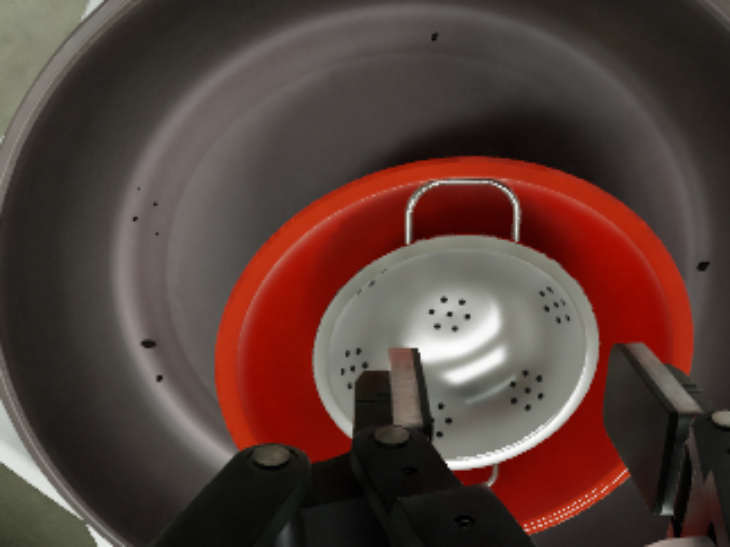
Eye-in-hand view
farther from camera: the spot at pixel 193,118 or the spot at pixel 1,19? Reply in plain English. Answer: The spot at pixel 1,19 is deeper.
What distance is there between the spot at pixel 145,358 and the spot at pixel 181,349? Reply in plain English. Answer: Just about 0.017 m.
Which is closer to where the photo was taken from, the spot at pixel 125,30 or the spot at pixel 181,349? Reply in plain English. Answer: the spot at pixel 125,30
